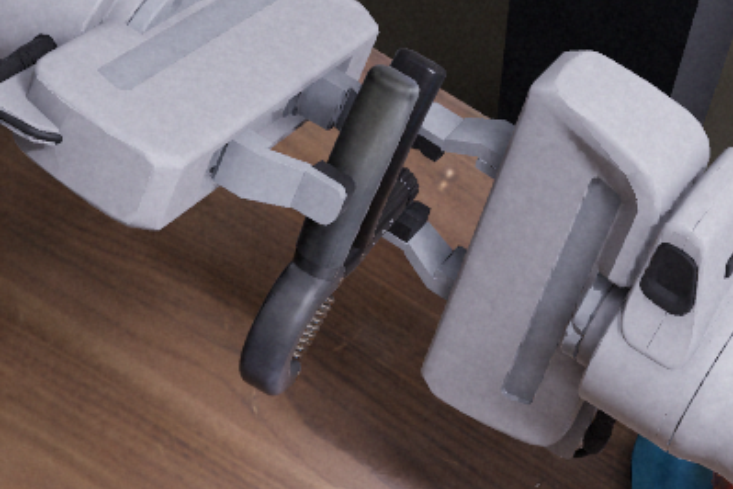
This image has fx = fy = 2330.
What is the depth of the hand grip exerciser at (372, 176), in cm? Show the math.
Real span ≈ 15.5 cm
Endpoints: (272, 396), (426, 58)
Span in the image = √((426 − 272)² + (396 − 58)²) = 371 px
Distance from the camera = focal length × real span / span in the image = 2330 × 15.5 / 371 = 97.3 cm
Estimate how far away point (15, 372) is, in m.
1.205
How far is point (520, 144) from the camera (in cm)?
96.4
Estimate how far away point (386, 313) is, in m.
1.229
